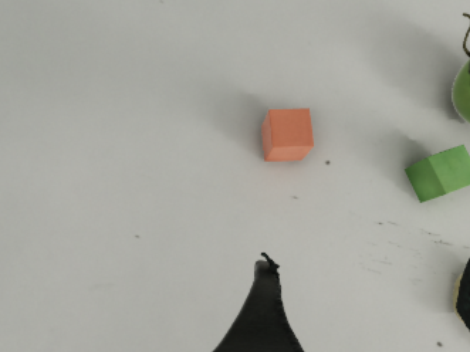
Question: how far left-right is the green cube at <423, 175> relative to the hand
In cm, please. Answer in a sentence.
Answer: The side-to-side move that centers the gripper on the green cube at <423, 175> is 12 cm to the right.

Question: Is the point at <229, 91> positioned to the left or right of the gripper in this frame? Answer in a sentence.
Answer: To bring the tool in line with the point at <229, 91>, nudge it left.

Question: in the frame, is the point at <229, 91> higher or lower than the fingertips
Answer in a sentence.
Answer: In the frame, the point at <229, 91> appears higher than the fingertips.

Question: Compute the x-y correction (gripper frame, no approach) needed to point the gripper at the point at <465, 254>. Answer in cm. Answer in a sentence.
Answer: The alignment correction needed for the point at <465, 254> in the gripper frame is 16 cm to the right and 8 cm down.

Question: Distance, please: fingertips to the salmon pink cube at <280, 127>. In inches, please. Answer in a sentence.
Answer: Distance from the claw tips to the salmon pink cube at <280, 127> is estimated at 7 in.

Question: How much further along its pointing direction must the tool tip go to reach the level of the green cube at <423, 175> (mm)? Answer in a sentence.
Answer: Along where the gripper points, the separation between its tips and the green cube at <423, 175> is 187 mm.

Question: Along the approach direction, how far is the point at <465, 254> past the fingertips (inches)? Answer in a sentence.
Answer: Projected onto the approach axis, the distance from the fingertips to the point at <465, 254> comes to 7 in.

